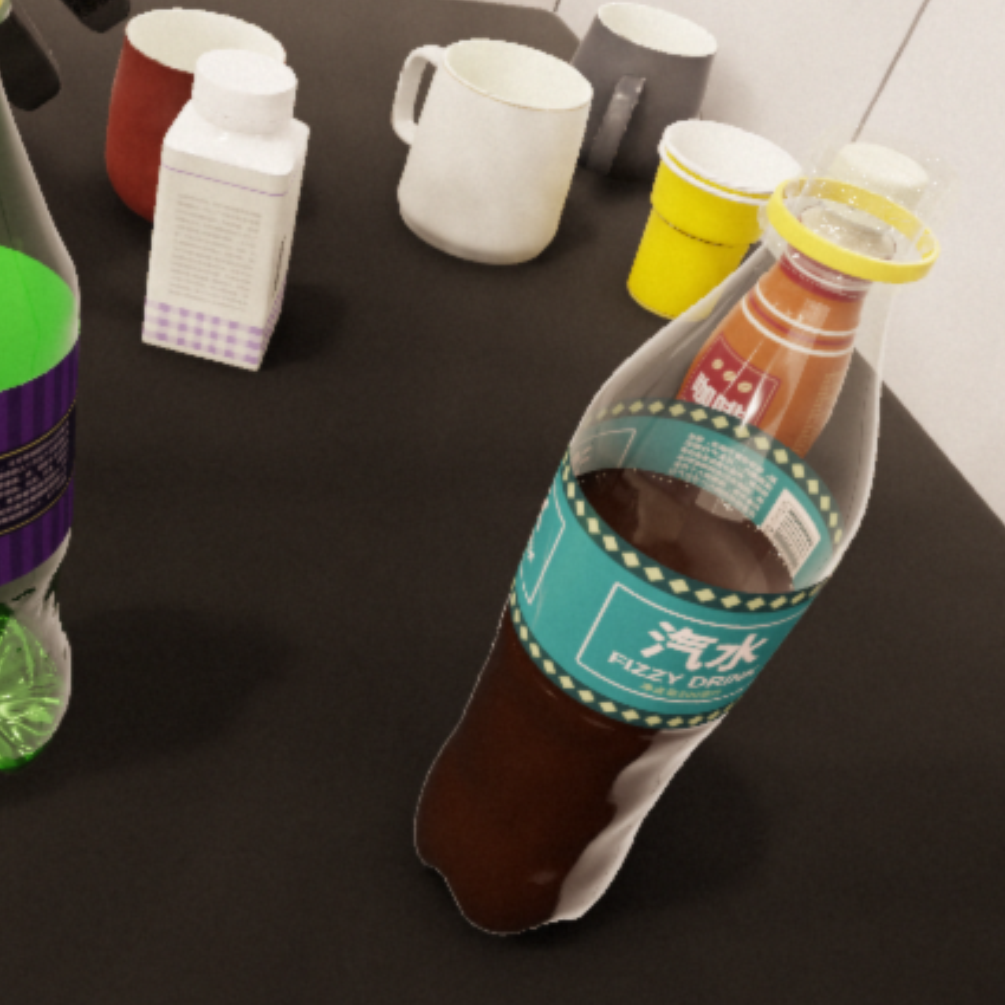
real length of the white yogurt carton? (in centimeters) Around 13.1cm.
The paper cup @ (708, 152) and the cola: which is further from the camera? The paper cup.
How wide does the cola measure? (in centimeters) Around 5.9cm.
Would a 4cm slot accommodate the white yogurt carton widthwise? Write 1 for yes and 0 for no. 0
